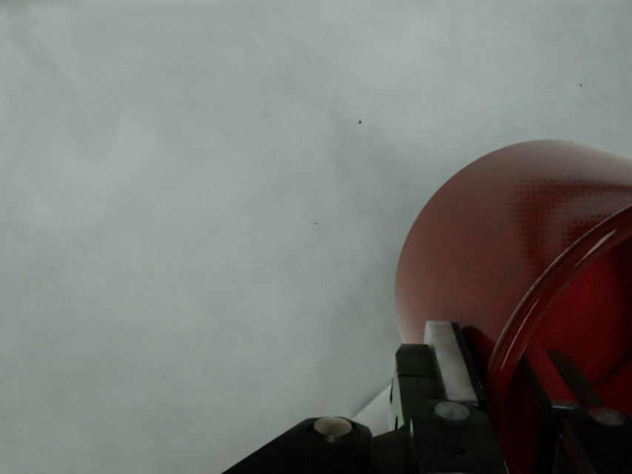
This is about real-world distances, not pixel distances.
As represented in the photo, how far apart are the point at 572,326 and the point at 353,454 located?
135 mm

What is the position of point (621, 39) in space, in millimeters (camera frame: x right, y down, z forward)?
(118, -76, 309)

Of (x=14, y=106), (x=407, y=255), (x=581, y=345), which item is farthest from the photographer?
(x=14, y=106)

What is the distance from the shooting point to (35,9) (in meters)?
0.272

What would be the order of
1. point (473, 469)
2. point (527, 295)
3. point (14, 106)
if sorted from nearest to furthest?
point (473, 469) < point (527, 295) < point (14, 106)

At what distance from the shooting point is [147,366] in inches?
12.16

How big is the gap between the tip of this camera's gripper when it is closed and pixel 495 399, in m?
0.028

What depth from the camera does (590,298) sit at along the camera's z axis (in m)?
0.225

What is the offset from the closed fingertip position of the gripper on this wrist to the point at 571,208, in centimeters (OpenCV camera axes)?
(1.7, -3.3, -1.1)

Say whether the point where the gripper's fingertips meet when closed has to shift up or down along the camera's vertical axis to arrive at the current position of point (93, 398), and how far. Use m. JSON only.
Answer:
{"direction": "down", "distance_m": 0.034}

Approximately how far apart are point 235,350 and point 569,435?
0.207 m

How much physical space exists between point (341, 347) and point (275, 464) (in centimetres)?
21.3

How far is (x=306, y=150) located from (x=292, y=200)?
20 mm

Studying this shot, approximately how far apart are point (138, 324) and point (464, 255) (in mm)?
167

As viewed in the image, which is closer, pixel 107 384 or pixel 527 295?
pixel 527 295

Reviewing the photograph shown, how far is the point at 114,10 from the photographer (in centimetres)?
27.7

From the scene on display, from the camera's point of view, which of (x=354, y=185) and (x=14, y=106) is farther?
(x=354, y=185)

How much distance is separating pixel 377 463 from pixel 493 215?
7.6cm

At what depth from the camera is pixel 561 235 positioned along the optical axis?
14.9 cm

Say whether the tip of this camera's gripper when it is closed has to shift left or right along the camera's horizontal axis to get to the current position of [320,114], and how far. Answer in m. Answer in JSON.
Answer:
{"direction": "left", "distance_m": 0.031}

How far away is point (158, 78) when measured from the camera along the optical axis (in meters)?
0.284

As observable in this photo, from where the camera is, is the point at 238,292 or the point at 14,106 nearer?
the point at 14,106

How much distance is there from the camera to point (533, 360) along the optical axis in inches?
5.62

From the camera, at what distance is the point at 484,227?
17.4 cm

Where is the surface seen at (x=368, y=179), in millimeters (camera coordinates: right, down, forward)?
(20, -22, 306)

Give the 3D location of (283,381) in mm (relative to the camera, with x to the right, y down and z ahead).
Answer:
(-13, 58, 320)

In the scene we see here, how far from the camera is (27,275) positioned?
0.962ft
